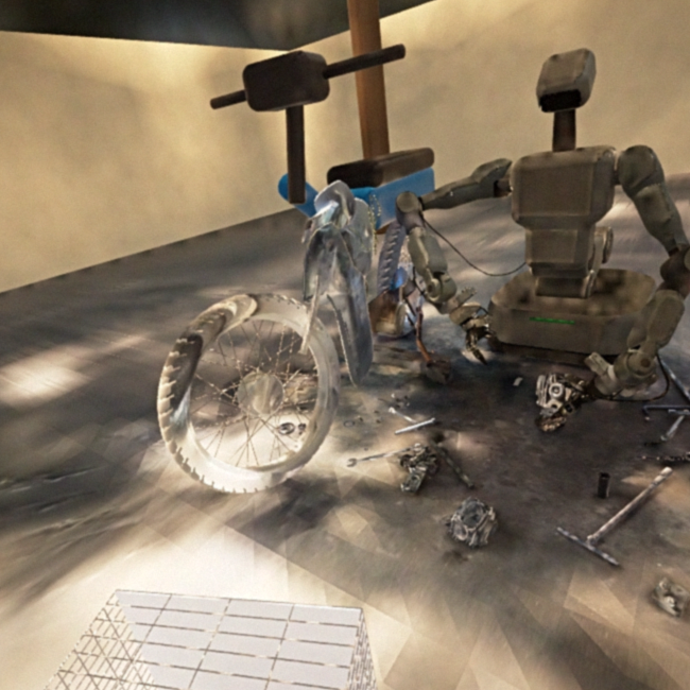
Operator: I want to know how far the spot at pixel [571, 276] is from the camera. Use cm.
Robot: 170
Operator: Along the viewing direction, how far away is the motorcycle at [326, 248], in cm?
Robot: 123
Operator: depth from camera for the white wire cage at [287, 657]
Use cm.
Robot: 71
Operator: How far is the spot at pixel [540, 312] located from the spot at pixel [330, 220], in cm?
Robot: 97
